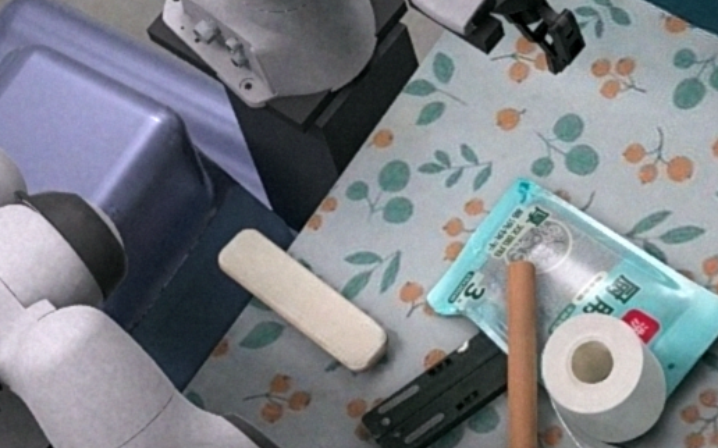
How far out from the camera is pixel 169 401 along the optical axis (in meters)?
3.744

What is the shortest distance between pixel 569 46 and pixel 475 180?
0.401 meters

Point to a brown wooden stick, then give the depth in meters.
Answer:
[519, 427], 4.277 meters

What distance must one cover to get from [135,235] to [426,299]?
0.323m

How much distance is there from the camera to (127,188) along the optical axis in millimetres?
4492

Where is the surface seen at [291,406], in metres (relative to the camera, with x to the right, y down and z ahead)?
(-0.065, 0.176, 4.368)

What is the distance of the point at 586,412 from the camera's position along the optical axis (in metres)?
4.182

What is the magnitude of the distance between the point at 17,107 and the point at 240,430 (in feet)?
2.825

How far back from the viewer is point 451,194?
4451 millimetres

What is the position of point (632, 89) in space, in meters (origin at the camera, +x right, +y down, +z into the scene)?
(0.270, -0.133, 4.472)

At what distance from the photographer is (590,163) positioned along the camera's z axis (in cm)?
444.0

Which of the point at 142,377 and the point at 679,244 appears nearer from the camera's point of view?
the point at 142,377

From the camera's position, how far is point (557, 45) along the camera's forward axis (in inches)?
160.40

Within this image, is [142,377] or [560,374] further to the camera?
[560,374]

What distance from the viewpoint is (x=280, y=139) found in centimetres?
463.2

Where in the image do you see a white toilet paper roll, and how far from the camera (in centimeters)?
(605,409), 417.8 centimeters

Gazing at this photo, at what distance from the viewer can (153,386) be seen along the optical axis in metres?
3.735

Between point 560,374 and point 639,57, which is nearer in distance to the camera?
point 560,374

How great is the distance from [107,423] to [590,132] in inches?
35.31
